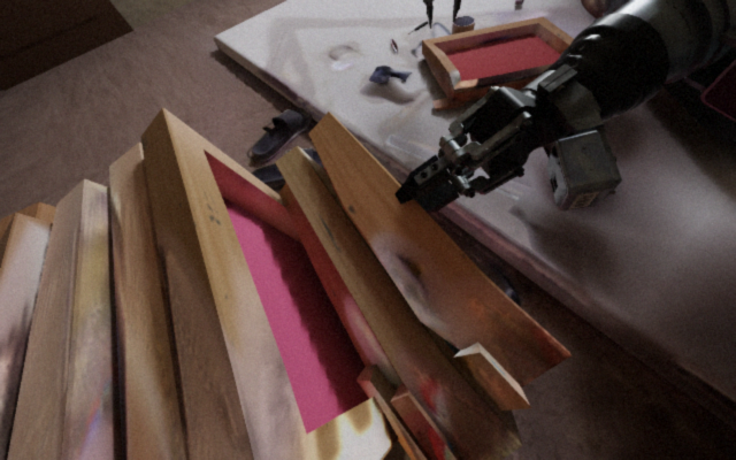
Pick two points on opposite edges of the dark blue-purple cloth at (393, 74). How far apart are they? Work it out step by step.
Physical size ≈ 14.8 cm
Edges: (372, 74), (410, 74)
Apparent size = 410 − 372 = 38 px
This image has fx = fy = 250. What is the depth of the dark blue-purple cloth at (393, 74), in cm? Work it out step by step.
Distance from the camera = focal length × physical size ÷ apparent size = 250 × 14.8 ÷ 38 = 97.4 cm
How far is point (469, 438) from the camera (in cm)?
15.8
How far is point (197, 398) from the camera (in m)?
0.113
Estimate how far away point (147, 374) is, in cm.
14.1
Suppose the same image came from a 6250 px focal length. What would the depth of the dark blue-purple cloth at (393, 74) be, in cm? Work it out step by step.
Distance from the camera = focal length × physical size ÷ apparent size = 6250 × 14.8 ÷ 38 = 2434.2 cm
